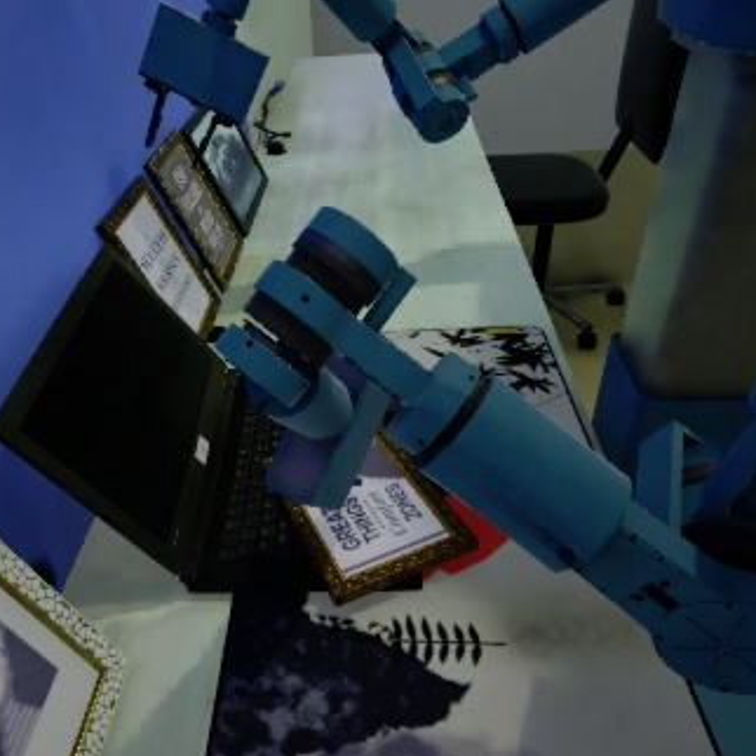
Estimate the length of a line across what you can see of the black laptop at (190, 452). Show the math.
True size ≈ 32.5 cm
Edge pixels: (44, 336), (300, 539)
Apparent size = √((300 − 44)² + (539 − 336)²) = 327 px
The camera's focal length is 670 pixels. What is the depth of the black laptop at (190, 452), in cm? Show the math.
Distance = focal length × true size ÷ apparent size = 670 × 32.5 ÷ 327 = 66.6 cm
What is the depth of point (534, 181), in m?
2.127
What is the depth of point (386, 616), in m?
0.631
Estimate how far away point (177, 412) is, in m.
0.766
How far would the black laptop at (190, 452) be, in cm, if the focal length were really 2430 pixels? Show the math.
Distance = focal length × true size ÷ apparent size = 2430 × 32.5 ÷ 327 = 241.5 cm
